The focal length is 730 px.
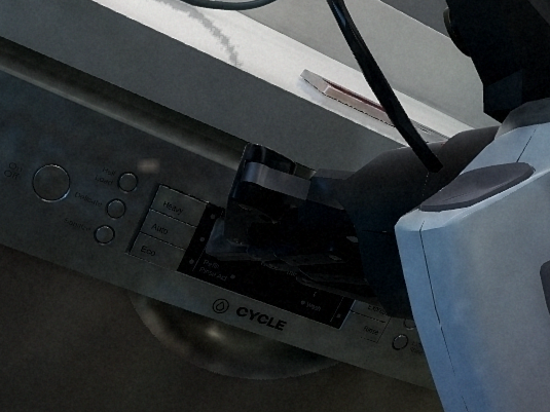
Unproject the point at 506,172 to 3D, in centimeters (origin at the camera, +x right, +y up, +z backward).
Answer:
(6.5, 1.0, -21.8)

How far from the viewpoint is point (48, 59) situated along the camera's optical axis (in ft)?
1.41

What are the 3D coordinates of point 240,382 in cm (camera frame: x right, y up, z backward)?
(-2.4, -11.8, -49.7)

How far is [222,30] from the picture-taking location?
611 mm

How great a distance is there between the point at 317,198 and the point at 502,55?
0.09m

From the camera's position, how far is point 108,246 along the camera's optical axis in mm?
418

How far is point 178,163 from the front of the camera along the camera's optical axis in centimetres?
41.9

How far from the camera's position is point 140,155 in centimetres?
41.0

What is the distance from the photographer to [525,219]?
0.672 feet

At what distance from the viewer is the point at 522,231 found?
0.670 feet

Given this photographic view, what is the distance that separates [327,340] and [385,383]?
0.248 feet

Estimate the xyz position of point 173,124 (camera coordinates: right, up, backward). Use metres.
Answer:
(-0.062, 0.050, -0.441)

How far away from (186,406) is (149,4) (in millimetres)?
281

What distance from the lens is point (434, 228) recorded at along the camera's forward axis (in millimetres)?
196

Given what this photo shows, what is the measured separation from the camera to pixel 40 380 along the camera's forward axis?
45.2cm

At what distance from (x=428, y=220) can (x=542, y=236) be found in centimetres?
3.2
